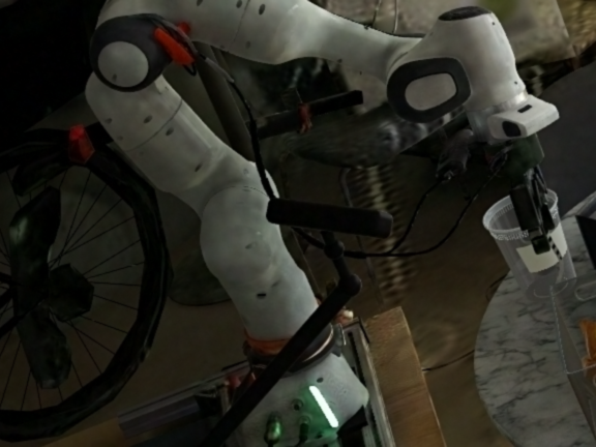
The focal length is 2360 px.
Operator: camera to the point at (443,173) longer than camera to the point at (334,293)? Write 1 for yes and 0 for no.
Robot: 1
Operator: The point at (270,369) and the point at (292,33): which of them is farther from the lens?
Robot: the point at (292,33)
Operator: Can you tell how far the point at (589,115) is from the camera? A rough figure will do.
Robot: about 13 feet
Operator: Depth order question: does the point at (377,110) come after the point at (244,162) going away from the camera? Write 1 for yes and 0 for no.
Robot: 1
